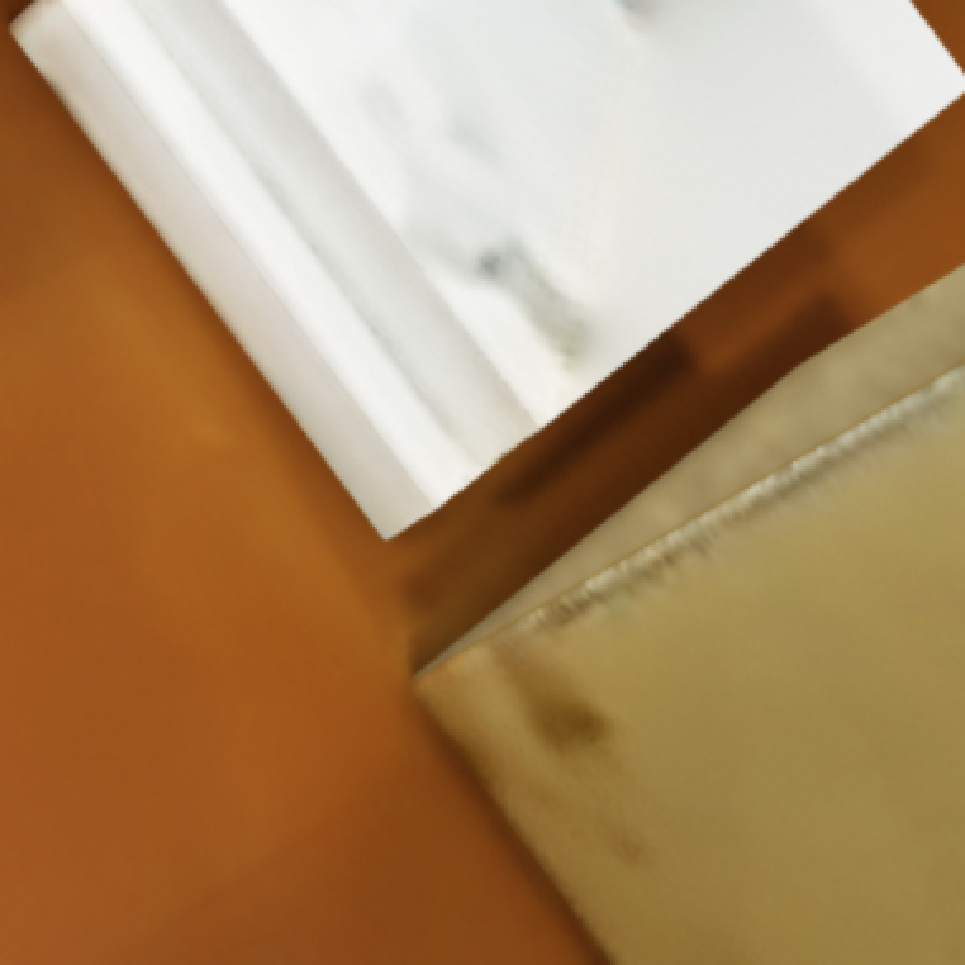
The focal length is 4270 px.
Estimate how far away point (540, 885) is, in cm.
80.8
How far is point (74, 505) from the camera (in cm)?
78.6
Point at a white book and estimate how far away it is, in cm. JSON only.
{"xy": [371, 431], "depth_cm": 80.4}
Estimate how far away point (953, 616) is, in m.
0.695
